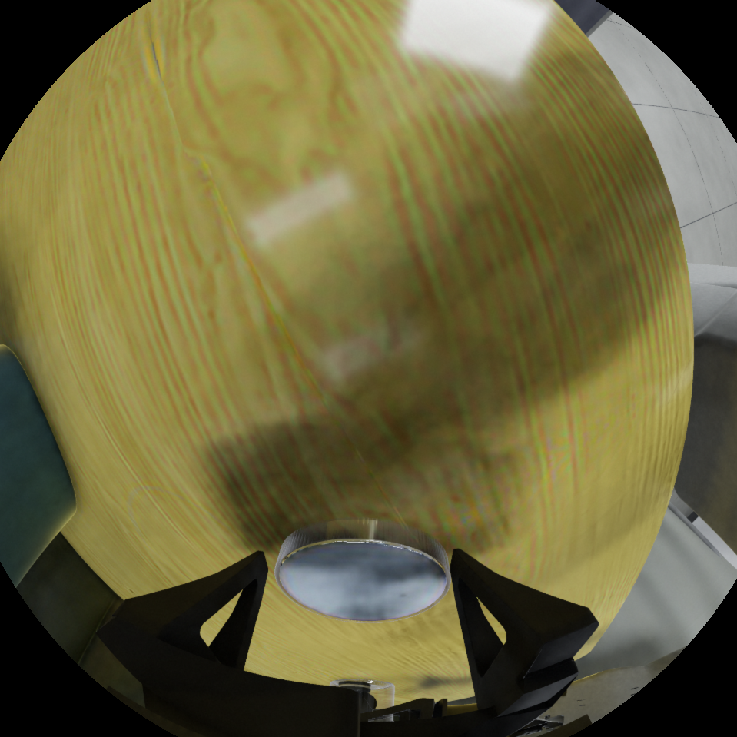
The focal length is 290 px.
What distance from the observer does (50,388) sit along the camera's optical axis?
107 mm

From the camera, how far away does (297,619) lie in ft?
0.495

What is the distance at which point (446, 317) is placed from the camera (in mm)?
89

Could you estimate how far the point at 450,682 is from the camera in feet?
0.723

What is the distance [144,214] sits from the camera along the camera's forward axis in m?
0.080

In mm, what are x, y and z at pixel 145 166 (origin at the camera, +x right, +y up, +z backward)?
(-92, 82, -74)

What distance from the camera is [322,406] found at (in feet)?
0.327

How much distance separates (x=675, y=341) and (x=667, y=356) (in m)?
0.010

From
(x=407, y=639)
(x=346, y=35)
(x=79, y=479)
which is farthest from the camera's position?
(x=407, y=639)

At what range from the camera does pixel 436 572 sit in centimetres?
10.9

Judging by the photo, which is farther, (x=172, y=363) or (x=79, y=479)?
(x=79, y=479)

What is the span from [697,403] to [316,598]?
0.305 metres

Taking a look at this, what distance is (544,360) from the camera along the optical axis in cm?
9.2

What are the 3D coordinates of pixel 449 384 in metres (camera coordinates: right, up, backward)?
(0.027, -0.006, -0.096)

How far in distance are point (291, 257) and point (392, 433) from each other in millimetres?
69

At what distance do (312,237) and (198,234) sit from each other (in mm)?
43

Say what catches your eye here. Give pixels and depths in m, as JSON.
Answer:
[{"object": "round jar lid", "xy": [348, 549], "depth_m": 0.105}]
